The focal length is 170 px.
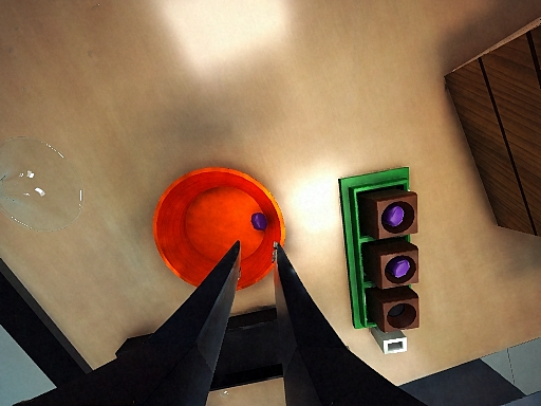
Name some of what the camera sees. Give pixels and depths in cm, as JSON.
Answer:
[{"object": "block", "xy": [368, 203], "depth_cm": 12.4}, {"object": "stemmed glass", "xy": [29, 186], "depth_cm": 12.7}, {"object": "tray", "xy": [374, 185], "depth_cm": 12.9}, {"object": "purple ball", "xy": [390, 216], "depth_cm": 11.7}]

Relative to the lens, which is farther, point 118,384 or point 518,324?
point 518,324

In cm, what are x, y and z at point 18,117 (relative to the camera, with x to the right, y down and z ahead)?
(-19.0, -6.4, 12.9)

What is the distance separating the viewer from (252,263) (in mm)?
142

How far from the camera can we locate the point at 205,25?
0.389 feet

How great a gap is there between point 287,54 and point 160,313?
0.25 m

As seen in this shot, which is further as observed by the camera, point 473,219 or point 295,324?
point 473,219

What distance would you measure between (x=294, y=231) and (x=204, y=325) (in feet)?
0.33

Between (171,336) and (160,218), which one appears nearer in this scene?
(171,336)

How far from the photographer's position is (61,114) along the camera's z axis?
129 mm

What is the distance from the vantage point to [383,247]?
131 mm

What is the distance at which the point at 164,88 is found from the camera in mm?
126

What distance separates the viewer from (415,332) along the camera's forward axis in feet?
0.56

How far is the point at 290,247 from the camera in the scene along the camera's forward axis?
15.2 centimetres

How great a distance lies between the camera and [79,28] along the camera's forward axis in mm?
118

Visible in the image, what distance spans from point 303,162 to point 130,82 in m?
0.14

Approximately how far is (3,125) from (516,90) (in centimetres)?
34.6

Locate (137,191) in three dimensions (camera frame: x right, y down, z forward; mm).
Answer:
(-109, -9, 141)
